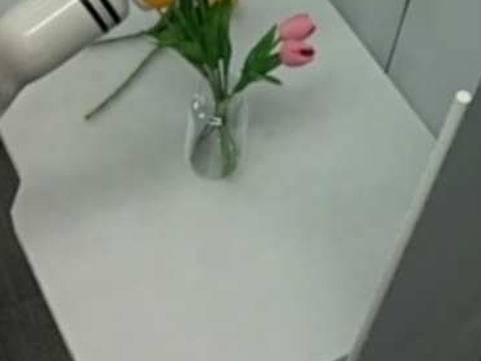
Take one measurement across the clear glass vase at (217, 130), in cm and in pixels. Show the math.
Physical size ≈ 7.8 cm
Edge pixels: (187, 127), (245, 133)
Size in pixels = √((245 − 187)² + (133 − 127)²) = 58 px
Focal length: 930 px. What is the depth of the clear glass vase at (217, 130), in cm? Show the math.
Depth = focal length × physical size / size in pixels = 930 × 7.8 / 58 = 125.1 cm
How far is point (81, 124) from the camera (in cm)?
133.7
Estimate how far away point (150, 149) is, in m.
1.331
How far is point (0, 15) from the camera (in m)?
1.438
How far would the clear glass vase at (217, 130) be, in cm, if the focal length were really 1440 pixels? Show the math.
Depth = focal length × physical size / size in pixels = 1440 × 7.8 / 58 = 193.7 cm
